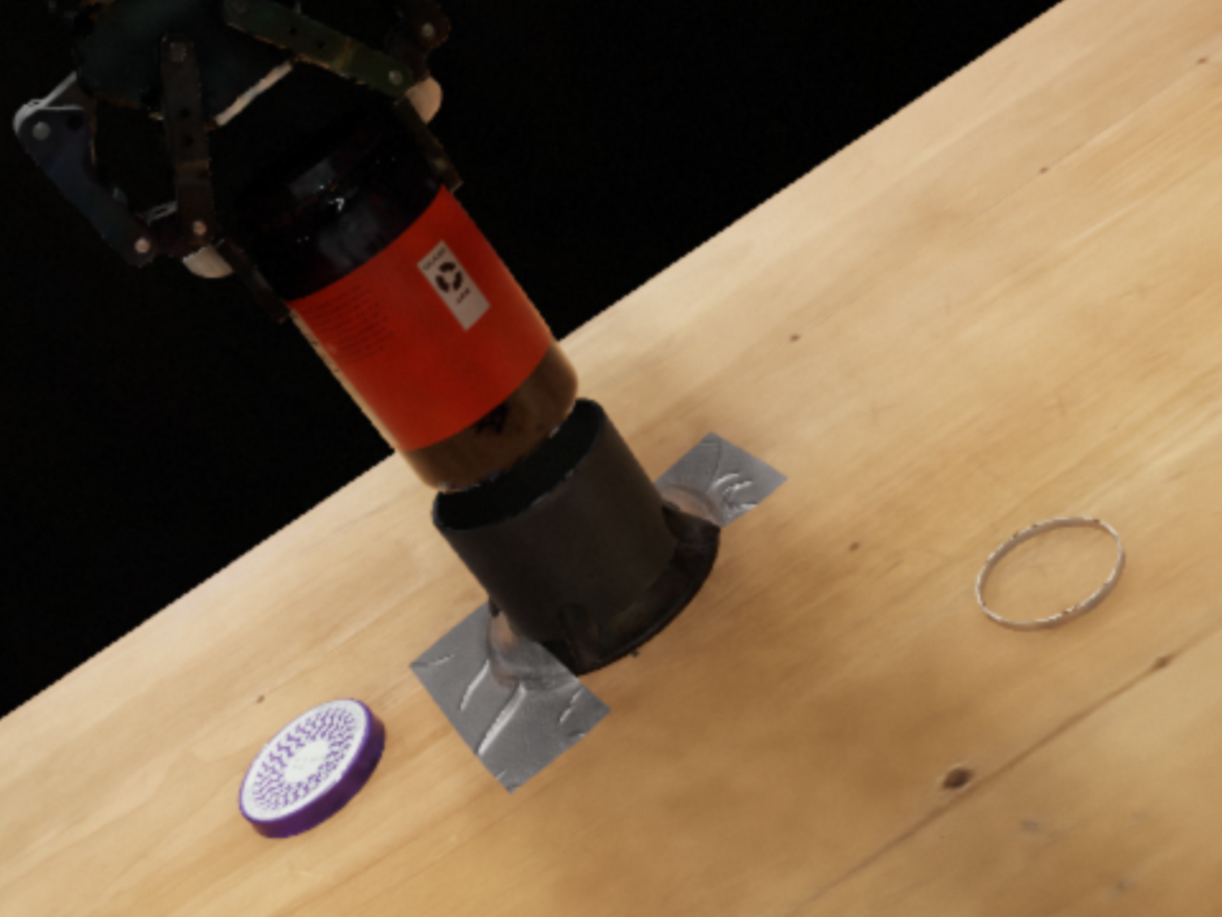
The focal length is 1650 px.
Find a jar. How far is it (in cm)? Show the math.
Pixel: (347, 258)
Endpoints: (290, 147), (524, 459)
Apparent size = √((524 - 290)² + (459 - 147)²) = 390 px
Real size ≈ 14.2 cm
Depth = focal length × real size / apparent size = 1650 × 14.2 / 390 = 60.1 cm
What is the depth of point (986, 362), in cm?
65.3
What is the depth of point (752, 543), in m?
0.642
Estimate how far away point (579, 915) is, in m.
0.534
